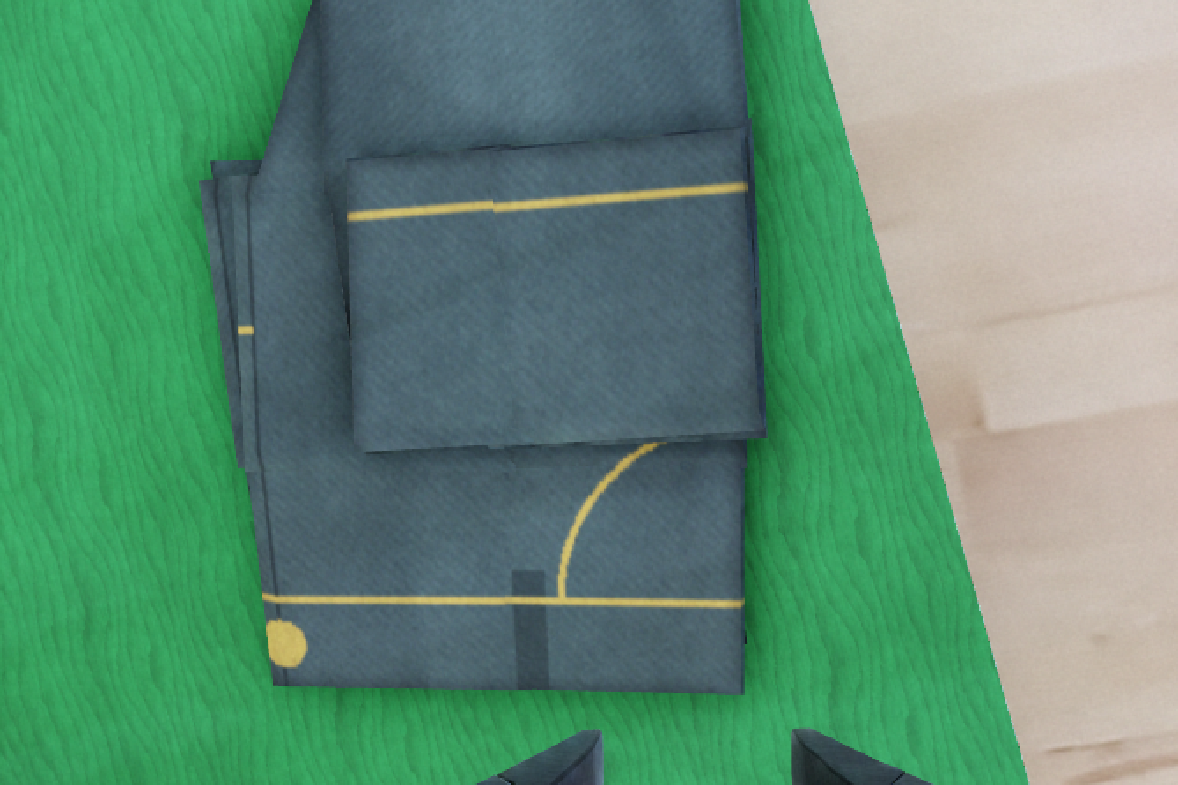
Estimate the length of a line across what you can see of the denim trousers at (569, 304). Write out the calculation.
Physical size ≈ 16.3 cm
Opposite edges: (220, 334), (760, 288)
Apparent size = √((760 - 220)² + (334 - 288)²) = 542 px
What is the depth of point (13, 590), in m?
0.254
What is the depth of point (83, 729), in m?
0.254
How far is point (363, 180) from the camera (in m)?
0.206
